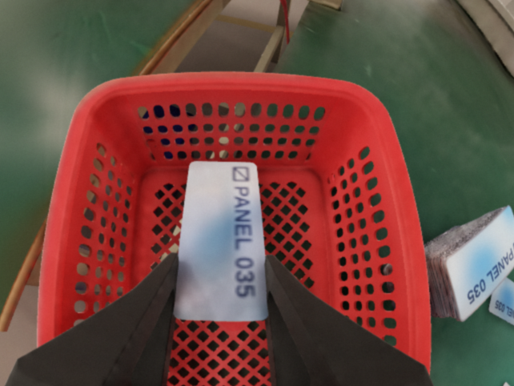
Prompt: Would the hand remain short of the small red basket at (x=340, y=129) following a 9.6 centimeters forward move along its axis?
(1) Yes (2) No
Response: (2)

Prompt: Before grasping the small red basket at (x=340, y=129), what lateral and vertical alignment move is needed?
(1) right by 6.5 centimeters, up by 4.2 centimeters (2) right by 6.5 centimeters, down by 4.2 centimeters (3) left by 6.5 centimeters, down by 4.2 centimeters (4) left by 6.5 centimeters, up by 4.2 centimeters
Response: (1)

